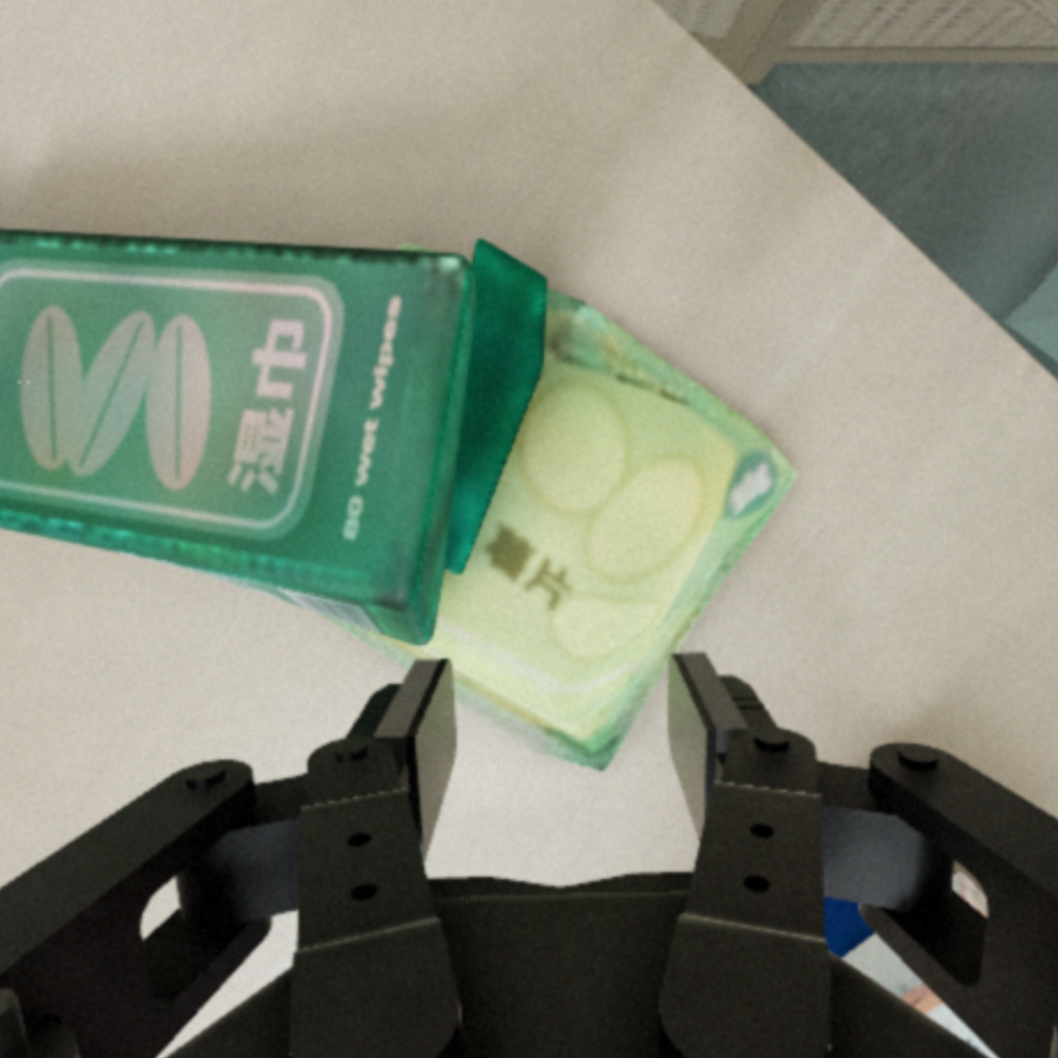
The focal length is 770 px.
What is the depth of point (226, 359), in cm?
19.6
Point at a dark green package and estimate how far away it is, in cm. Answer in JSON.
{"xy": [246, 444], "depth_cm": 19.6}
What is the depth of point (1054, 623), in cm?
27.1
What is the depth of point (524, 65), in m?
0.230
